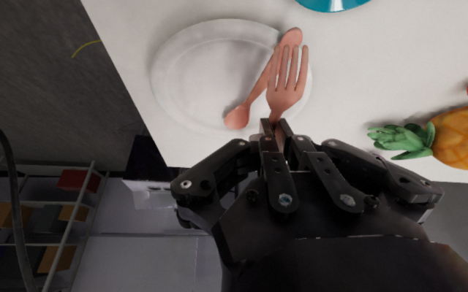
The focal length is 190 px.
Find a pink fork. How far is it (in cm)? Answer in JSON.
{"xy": [284, 95], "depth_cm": 12.9}
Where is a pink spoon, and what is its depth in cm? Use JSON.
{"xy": [238, 120], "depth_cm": 26.7}
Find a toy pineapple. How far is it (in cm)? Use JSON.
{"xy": [443, 131], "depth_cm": 24.5}
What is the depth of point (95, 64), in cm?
110.4
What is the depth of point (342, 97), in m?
0.236
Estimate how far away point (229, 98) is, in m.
0.237
